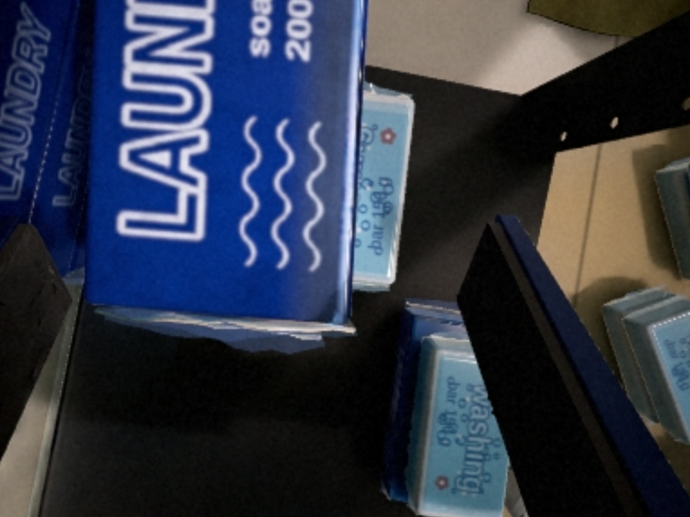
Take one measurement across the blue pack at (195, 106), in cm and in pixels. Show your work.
Real span ≈ 6.1 cm
Endpoints: (90, 103), (362, 113)
Span in pixels = sqrt((362 - 90)^2 + (113 - 103)^2) = 272 px
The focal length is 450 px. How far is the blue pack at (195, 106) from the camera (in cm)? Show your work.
Depth = focal length * real span / span in pixels = 450 * 6.1 / 272 = 10.1 cm
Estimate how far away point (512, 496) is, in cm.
30.6
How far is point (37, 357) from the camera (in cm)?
8.8
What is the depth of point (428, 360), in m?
0.261
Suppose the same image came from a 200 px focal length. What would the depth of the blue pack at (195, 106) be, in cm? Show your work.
Depth = focal length * real span / span in pixels = 200 * 6.1 / 272 = 4.5 cm
